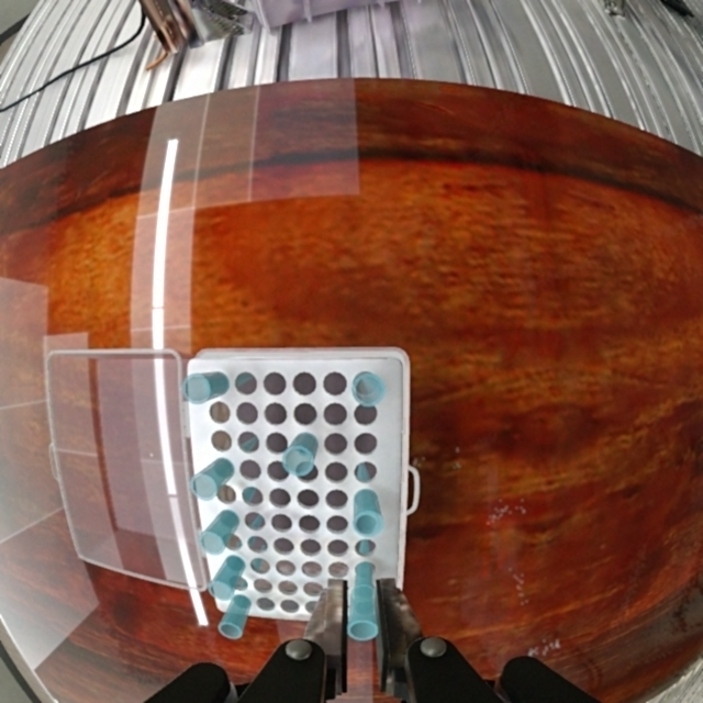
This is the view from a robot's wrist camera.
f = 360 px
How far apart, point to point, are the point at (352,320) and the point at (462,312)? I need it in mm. 58 millimetres
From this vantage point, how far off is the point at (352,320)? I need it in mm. 179 millimetres
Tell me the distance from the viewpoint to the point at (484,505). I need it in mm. 179 millimetres
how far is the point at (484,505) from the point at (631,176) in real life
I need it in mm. 245 millimetres
